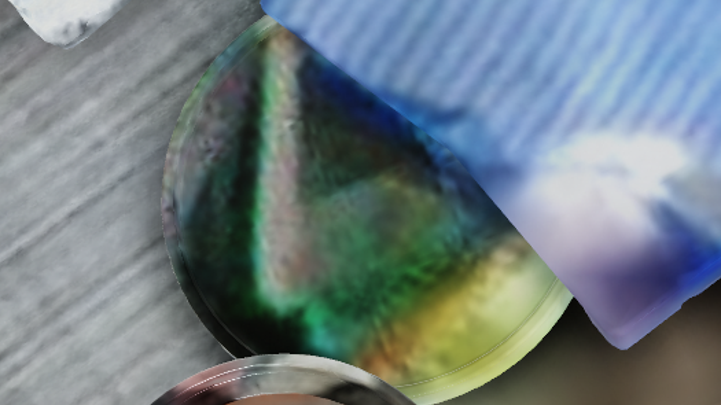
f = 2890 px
Operator: depth of the point at 593,326
[a] 672 millimeters
[b] 2996 millimeters
[c] 318 millimeters
[d] 1419 millimeters
Robot: [a]
Operator: What's the distance from my viewpoint to the point at 191,272?
[a] 457 millimeters
[b] 677 millimeters
Robot: [b]
Operator: From the camera's point of view, is the point at 703,128 more than 400 millimeters away?
[a] No
[b] Yes
Robot: [b]
Operator: Would the point at 539,283 be more than 530 millimeters from the camera in this shot?
[a] No
[b] Yes
Robot: [b]
